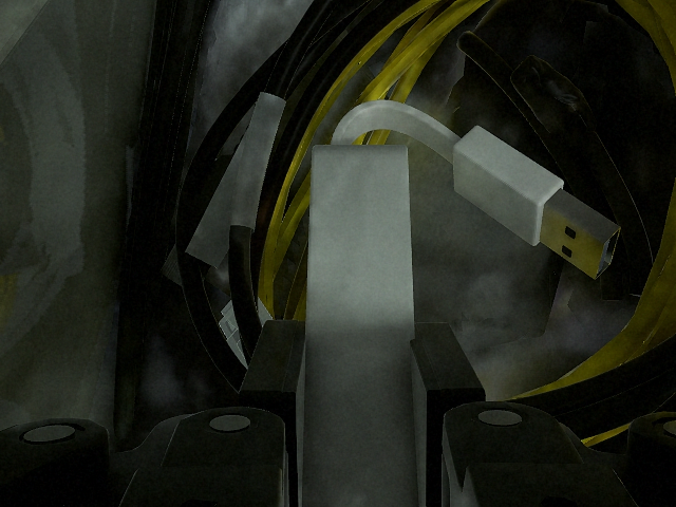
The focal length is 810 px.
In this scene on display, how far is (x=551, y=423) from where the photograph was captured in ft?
0.290

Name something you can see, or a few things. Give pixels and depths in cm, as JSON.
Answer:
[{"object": "black coiled cable", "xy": [211, 192], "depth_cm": 21.0}]

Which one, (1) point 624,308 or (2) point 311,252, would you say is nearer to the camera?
(2) point 311,252

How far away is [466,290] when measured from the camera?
20.8 cm

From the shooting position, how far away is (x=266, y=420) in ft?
0.300

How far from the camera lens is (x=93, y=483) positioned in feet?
0.266

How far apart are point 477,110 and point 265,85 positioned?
0.188 feet

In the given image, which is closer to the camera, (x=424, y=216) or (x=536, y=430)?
(x=536, y=430)

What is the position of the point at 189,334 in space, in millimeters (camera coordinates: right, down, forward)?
(-42, 23, 229)

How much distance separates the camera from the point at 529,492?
0.063m

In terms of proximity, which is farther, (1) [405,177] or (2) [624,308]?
(2) [624,308]

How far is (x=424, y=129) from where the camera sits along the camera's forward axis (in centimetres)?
15.2

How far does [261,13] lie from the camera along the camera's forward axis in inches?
9.78

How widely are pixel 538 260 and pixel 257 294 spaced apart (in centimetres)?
7.1

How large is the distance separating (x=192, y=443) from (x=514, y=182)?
0.247 feet

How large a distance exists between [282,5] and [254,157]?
0.072m

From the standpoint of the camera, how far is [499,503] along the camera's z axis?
0.061 metres

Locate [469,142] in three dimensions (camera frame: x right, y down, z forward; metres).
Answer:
(0.023, -0.019, 0.142)
